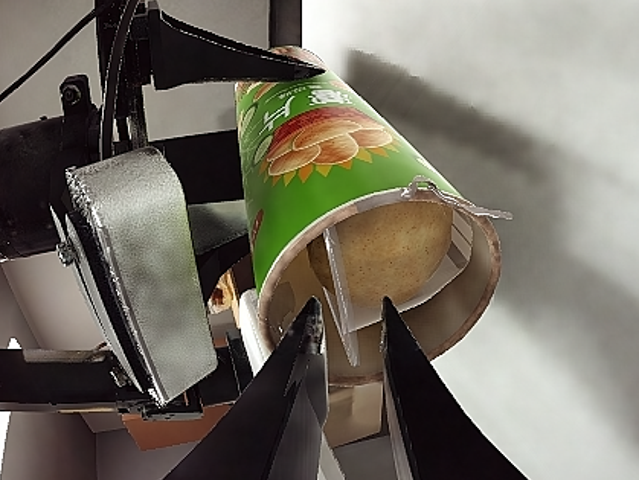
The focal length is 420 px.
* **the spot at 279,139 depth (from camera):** 13.6 cm
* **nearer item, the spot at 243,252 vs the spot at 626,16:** the spot at 626,16
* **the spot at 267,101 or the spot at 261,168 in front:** the spot at 261,168
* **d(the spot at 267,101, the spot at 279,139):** 4.5 cm
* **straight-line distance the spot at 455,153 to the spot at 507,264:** 5.3 cm
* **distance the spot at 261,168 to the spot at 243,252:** 7.9 cm
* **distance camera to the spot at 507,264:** 15.2 cm
